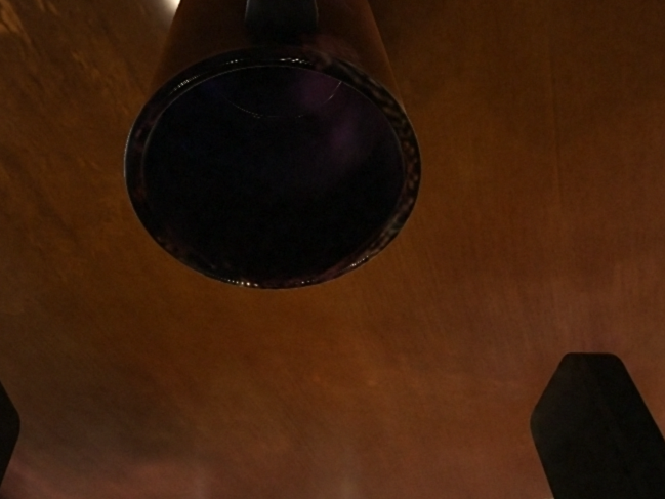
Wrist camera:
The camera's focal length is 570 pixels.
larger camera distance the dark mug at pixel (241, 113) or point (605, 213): Point (605, 213).
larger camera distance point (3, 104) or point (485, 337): Point (485, 337).
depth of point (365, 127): 212 mm.
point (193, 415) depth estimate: 410 mm.
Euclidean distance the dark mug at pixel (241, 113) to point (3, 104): 104 mm.
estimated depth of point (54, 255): 295 mm.
